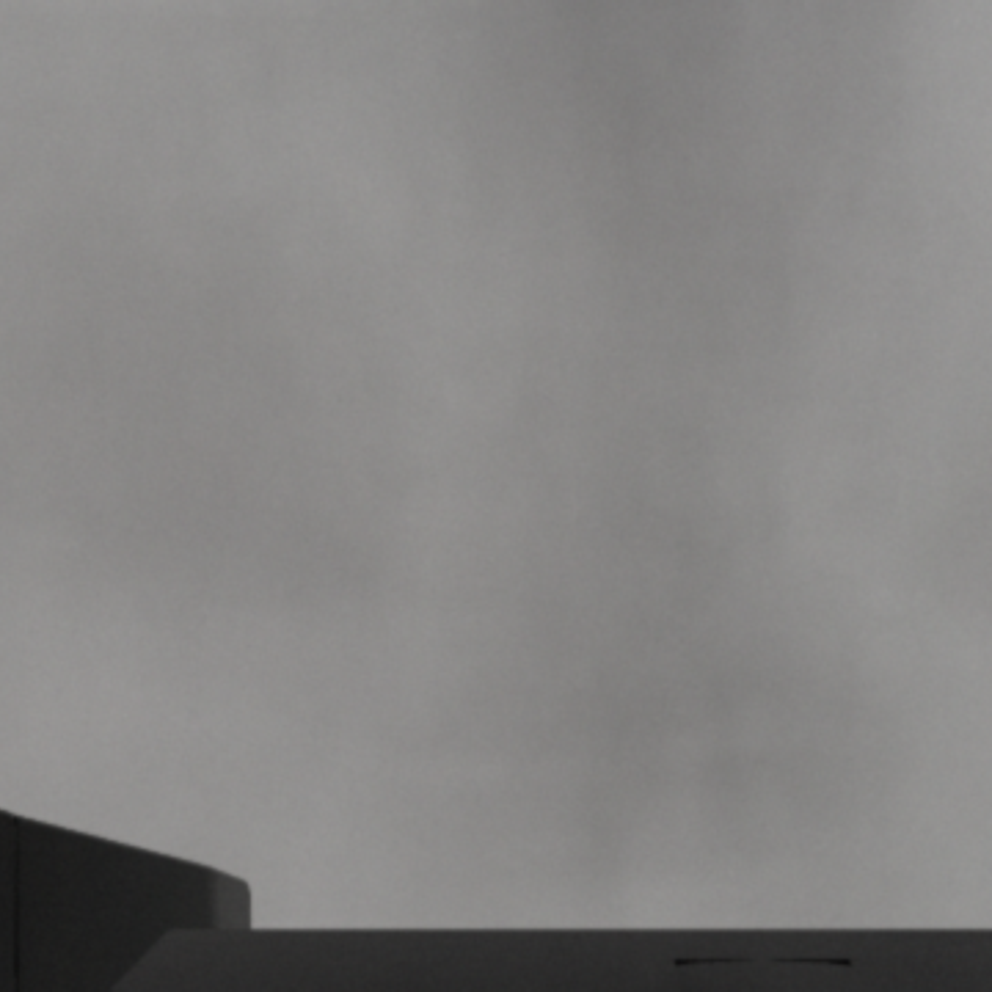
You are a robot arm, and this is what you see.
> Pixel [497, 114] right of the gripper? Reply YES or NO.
NO
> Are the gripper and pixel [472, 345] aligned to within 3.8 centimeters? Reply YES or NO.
NO
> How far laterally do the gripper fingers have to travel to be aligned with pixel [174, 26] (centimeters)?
left 7.7 centimeters
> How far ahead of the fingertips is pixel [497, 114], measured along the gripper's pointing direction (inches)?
3.7 inches
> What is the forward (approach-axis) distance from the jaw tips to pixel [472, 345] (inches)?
4.0 inches
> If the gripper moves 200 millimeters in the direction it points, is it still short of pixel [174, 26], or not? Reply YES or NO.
NO
